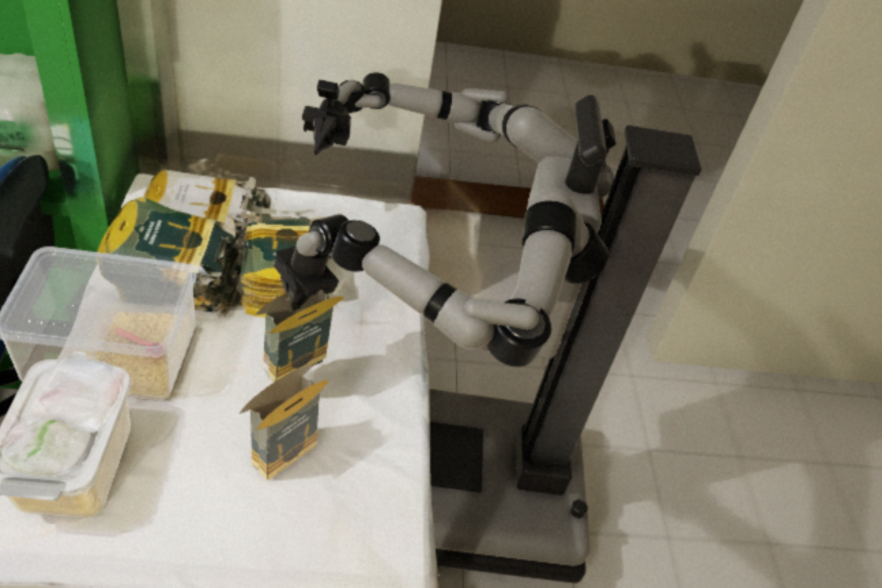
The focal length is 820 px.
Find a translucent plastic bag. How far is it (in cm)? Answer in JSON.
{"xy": [76, 385], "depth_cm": 132.4}
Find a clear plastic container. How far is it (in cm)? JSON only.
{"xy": [117, 305], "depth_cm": 146.4}
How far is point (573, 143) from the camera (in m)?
1.657
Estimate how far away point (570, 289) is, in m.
1.625
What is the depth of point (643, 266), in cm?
161.8
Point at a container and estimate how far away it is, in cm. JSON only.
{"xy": [56, 487], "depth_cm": 121.9}
